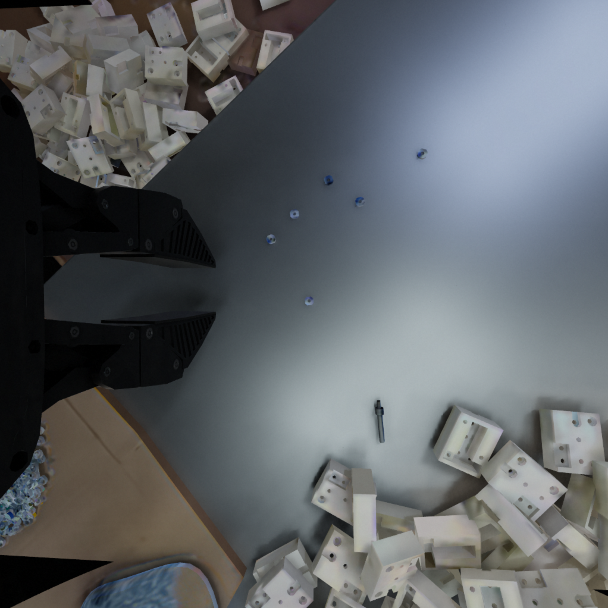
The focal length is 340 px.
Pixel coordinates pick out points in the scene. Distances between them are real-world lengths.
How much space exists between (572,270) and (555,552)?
17.3cm

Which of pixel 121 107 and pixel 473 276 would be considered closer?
pixel 473 276

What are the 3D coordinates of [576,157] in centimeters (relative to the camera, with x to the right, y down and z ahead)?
(17.0, -9.1, 21.0)

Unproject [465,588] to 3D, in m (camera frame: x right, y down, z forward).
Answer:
(0.088, 0.155, 0.183)

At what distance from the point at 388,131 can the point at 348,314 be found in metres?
0.12

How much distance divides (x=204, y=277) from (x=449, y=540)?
22.5cm

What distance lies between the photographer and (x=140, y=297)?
0.811 ft

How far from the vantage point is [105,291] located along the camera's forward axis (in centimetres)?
25.0

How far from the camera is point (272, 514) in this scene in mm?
241

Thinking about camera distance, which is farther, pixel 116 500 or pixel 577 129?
pixel 116 500

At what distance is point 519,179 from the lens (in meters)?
0.21

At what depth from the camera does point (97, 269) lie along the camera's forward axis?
250mm

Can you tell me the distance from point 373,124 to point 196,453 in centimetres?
26.1

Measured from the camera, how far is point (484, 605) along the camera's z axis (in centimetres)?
18.5

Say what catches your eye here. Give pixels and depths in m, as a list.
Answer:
- white block (101, 113): 0.306 m

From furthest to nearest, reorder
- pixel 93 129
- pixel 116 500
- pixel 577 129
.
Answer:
pixel 93 129 > pixel 116 500 > pixel 577 129

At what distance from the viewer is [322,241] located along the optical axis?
0.756ft

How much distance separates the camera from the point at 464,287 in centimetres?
22.1
